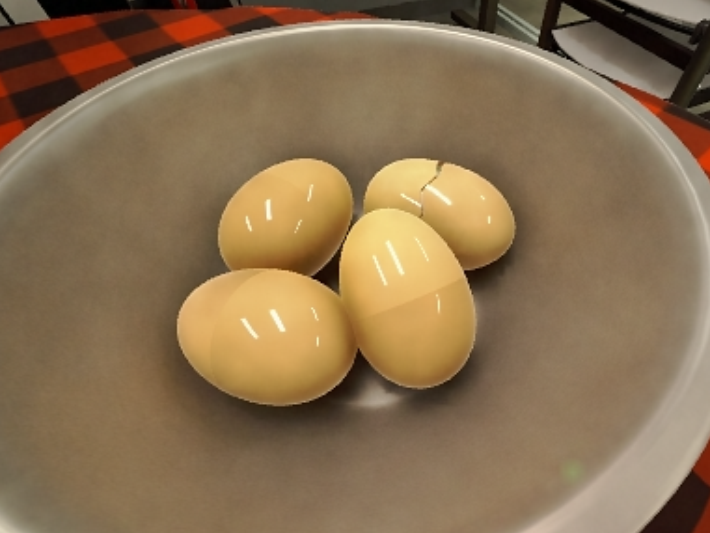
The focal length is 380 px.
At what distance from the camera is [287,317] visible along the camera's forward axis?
0.374 ft

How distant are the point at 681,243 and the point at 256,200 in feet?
0.432

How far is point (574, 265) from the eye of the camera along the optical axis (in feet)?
0.397

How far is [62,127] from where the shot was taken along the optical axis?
136 mm

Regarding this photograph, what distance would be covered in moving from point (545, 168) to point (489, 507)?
0.125 meters

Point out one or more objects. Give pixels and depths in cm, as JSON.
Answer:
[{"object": "egg", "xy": [427, 302], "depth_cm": 11.0}]

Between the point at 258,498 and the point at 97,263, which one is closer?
the point at 258,498

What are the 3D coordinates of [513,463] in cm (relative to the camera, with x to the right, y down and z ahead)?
(3.7, 4.4, 7.7)

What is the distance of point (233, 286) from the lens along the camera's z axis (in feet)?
0.411

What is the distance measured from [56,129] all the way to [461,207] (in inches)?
5.03

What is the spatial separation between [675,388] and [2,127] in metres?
0.376

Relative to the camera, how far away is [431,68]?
0.160 metres

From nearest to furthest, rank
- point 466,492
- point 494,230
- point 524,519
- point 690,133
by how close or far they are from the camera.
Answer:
1. point 524,519
2. point 466,492
3. point 494,230
4. point 690,133

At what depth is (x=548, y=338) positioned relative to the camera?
4.62 inches

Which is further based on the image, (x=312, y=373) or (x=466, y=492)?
(x=312, y=373)

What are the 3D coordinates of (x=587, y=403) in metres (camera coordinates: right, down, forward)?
(0.054, 0.031, 0.076)

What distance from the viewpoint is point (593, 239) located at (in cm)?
11.5

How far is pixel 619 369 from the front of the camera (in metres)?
0.074
